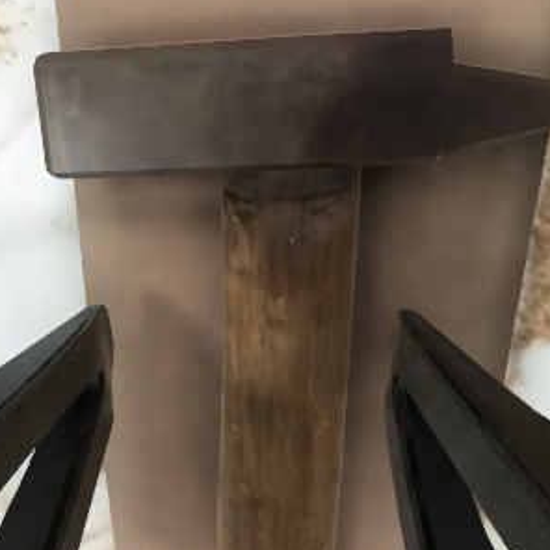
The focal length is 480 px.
The range from the camera to the hammer at (292, 346) is 103 mm.
Measured from the camera, point (340, 205) is 90 mm away.
The camera sees point (458, 125) at a depth of 80 mm.
